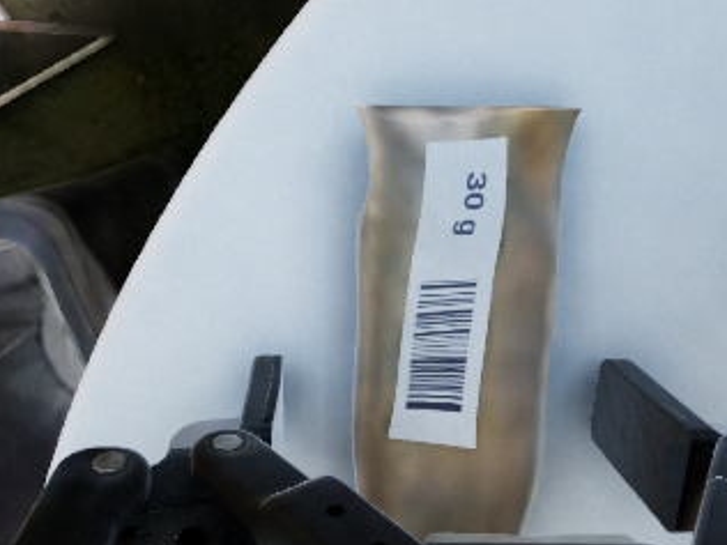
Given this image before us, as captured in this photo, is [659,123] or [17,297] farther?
[17,297]

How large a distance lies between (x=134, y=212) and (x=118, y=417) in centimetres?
54.7

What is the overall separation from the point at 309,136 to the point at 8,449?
709 millimetres

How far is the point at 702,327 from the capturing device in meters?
0.164

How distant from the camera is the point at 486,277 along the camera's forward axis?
5.36 inches

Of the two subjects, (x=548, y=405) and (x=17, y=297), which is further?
(x=17, y=297)

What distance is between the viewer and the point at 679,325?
0.163 meters

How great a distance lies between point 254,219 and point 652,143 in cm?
8.7

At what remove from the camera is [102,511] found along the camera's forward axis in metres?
0.094

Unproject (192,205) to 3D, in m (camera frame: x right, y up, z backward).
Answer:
(-0.037, 0.014, -0.145)

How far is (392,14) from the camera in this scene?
137mm

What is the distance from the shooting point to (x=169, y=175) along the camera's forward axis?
3.055 feet

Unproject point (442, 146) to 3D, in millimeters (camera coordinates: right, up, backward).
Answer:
(14, 23, -125)

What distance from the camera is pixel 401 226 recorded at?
130 mm

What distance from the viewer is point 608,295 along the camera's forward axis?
0.159 m

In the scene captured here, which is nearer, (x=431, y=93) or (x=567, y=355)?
(x=431, y=93)

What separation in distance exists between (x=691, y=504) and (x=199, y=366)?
0.349 ft
